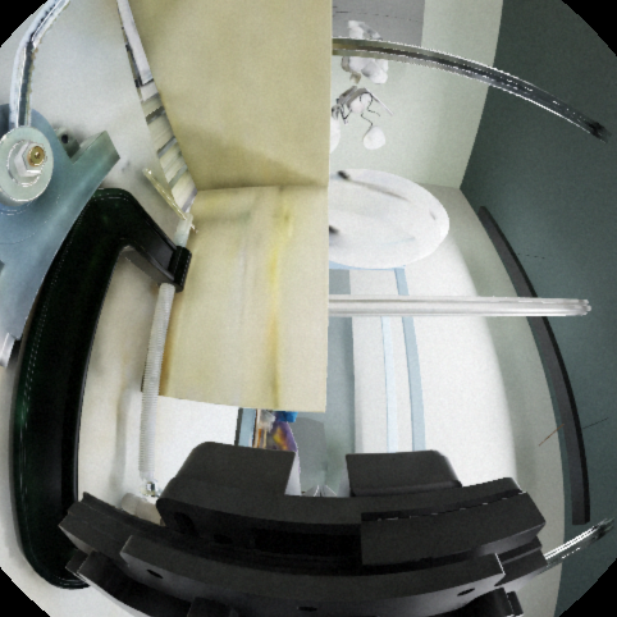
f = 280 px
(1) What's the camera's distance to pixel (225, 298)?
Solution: Around 24.8 centimeters.
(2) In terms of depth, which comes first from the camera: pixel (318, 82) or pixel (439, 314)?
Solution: Pixel (318, 82) is nearer the lens.
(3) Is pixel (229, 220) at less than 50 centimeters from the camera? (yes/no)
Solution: yes
